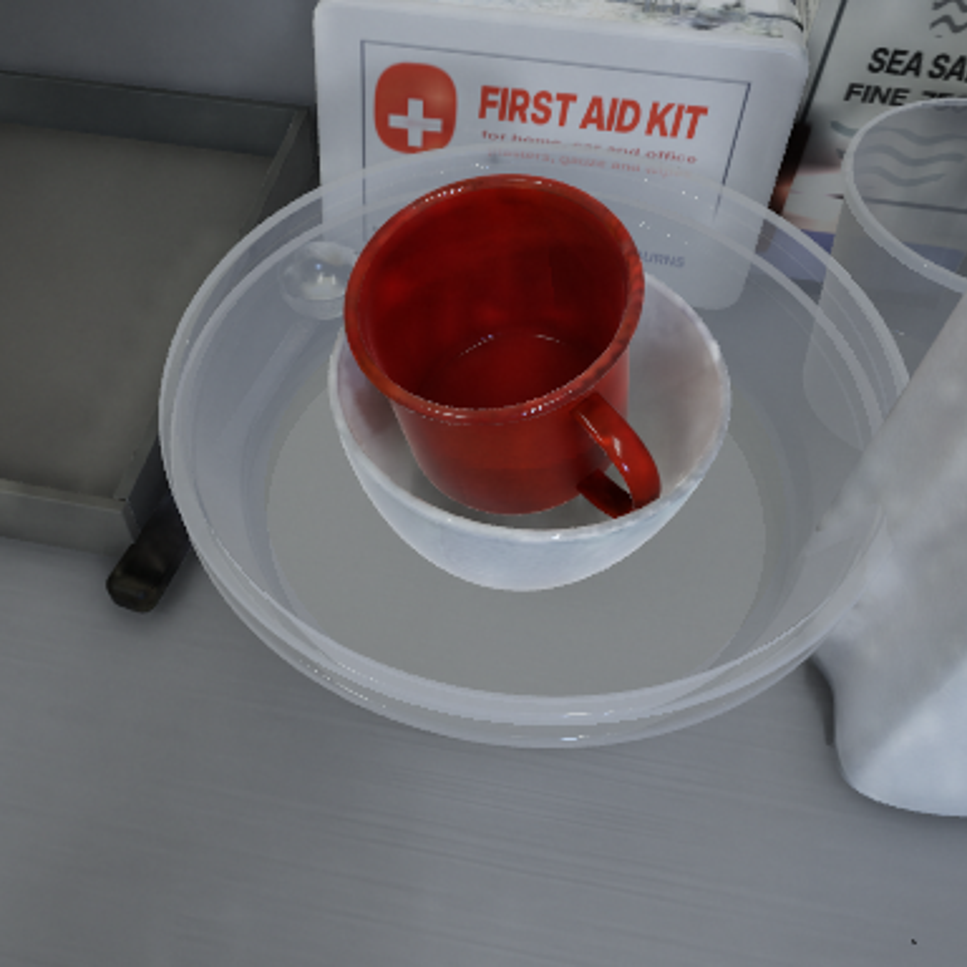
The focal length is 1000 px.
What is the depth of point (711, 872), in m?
0.329
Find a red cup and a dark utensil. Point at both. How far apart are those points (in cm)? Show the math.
Red cup: at (487, 331), depth ~ 38.3 cm
Dark utensil: at (139, 590), depth ~ 37.4 cm
Difference across the image ~ 16.4 cm
Depth difference = 38.3 - 37.4 = 0.9 cm
Straight-line distance = sqrt(difference across the image**2 + depth difference**2) = sqrt(16.4**2 + 0.9**2) = 16.4 cm
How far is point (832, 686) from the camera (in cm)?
36.6
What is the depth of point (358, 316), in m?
0.307
